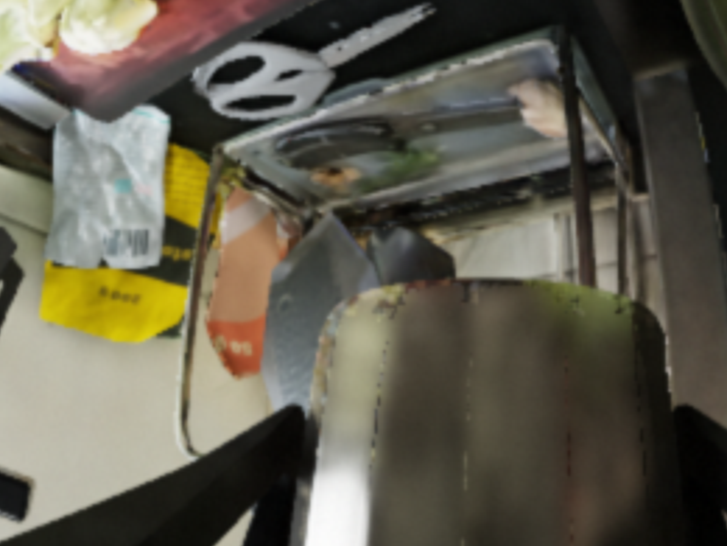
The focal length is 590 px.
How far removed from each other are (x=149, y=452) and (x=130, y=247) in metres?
0.194

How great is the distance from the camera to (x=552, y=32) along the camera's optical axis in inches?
13.13

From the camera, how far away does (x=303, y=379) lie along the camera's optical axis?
38.5cm

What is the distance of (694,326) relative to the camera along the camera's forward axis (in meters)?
0.297

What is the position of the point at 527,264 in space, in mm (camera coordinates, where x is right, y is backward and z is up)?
(143, -502, 7)

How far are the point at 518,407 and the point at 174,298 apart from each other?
1.590 feet

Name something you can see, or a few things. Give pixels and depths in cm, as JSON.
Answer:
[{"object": "rack", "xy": [504, 155], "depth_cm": 47.7}, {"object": "steel cup", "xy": [429, 499], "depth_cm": 7.4}]

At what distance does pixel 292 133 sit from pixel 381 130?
76 millimetres

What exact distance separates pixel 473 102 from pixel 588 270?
0.616ft

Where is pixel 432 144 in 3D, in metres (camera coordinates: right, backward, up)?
(0.055, -0.471, 0.105)

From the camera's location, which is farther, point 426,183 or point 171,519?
point 426,183

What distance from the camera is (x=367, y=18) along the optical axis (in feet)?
1.123

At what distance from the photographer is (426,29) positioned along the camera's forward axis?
0.347 metres

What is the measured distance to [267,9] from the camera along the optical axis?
317 millimetres

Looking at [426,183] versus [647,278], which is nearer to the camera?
[647,278]

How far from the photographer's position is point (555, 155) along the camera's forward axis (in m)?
0.466

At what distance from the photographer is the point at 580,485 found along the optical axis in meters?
0.072

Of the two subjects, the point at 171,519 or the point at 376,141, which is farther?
the point at 376,141
